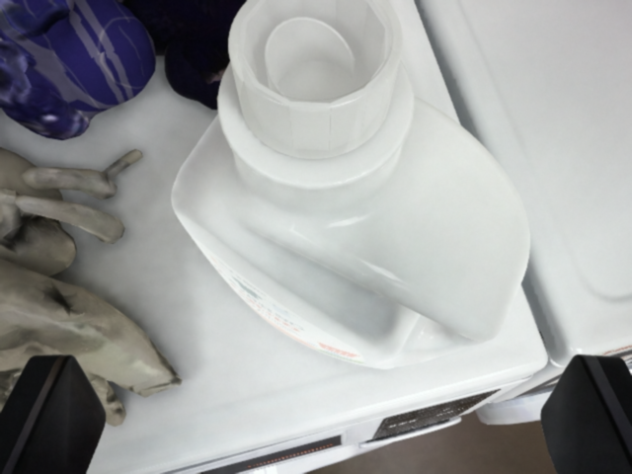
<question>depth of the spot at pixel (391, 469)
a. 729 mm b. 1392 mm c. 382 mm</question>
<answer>b.</answer>
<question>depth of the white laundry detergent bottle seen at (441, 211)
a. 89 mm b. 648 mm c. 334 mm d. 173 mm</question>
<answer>d.</answer>
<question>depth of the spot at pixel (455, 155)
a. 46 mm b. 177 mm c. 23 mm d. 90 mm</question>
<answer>b.</answer>
